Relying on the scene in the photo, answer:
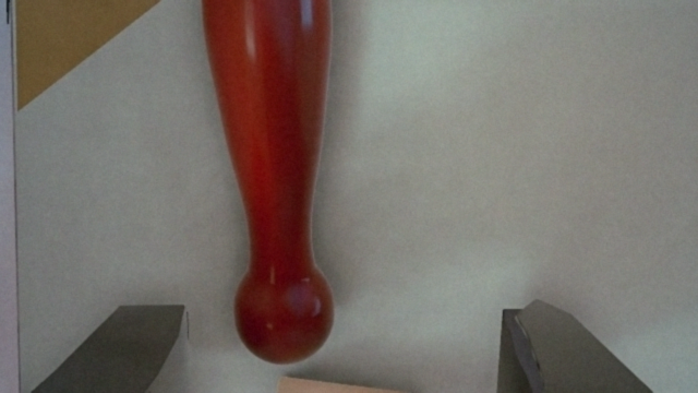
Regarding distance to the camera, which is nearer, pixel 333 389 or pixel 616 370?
pixel 616 370

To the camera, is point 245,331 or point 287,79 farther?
point 245,331

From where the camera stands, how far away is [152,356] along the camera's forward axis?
0.12 metres

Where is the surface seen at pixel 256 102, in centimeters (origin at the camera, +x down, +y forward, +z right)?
(-1.3, 11.6, -1.3)

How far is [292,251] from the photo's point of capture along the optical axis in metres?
0.13

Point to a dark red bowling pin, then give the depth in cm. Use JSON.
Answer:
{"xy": [267, 163], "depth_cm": 12.2}

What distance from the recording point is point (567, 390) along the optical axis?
0.11 meters

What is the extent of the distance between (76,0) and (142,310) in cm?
5.0

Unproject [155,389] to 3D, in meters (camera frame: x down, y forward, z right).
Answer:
(0.027, 0.115, -0.027)

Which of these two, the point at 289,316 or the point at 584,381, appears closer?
the point at 584,381

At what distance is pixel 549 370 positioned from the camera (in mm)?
114

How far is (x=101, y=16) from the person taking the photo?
0.13 meters

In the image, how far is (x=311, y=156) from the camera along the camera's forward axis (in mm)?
124

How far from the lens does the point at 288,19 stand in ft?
0.36

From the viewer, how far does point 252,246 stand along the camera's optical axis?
133 millimetres

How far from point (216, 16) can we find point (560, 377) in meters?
0.07
